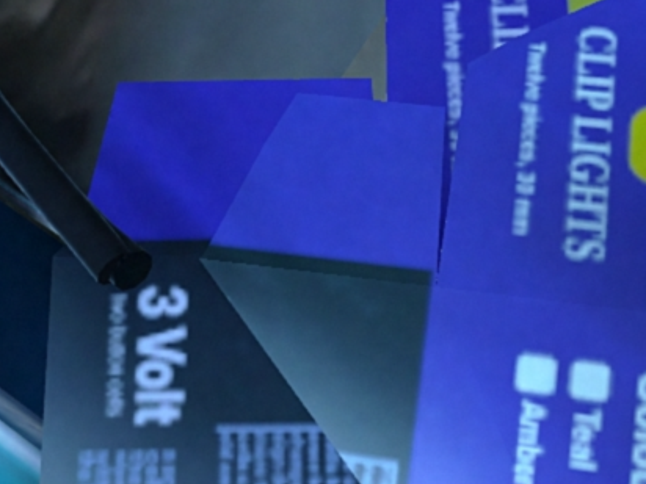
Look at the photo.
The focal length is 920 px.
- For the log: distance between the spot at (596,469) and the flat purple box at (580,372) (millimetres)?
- 11 mm.
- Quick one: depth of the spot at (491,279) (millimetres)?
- 112 mm.
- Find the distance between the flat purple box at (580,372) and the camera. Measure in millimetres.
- 108 mm.
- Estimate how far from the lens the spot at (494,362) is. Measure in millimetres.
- 110 mm.
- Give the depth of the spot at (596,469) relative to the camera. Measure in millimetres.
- 106 mm.
